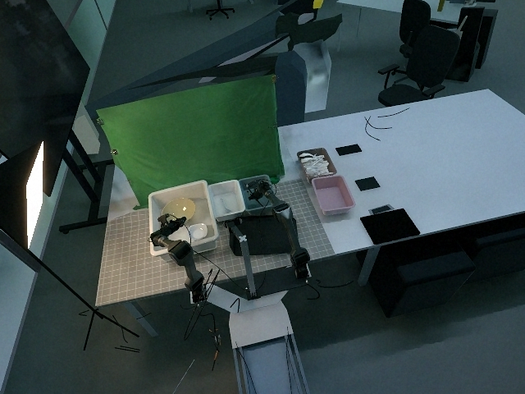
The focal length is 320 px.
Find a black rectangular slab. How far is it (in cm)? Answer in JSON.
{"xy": [367, 185], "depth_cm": 226.8}
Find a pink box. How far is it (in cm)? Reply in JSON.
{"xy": [332, 197], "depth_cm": 222.1}
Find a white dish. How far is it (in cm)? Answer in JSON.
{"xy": [196, 234], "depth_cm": 206.6}
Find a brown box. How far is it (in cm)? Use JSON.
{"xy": [331, 168], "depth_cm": 231.8}
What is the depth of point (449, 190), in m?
2.210
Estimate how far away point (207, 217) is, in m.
2.159
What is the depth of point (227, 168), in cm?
221.5
